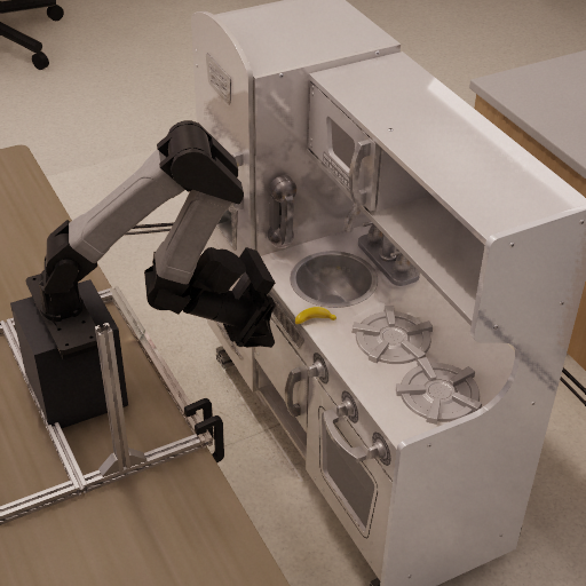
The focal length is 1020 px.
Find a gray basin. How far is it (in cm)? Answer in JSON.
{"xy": [340, 271], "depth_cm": 193.2}
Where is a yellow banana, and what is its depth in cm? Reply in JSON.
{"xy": [316, 314], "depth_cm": 177.4}
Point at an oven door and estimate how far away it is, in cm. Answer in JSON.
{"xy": [365, 484], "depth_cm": 175.1}
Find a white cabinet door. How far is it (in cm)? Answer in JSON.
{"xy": [293, 370], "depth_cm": 184.8}
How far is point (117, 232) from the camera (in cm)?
156.9
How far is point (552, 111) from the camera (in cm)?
229.6
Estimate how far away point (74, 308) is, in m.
1.652
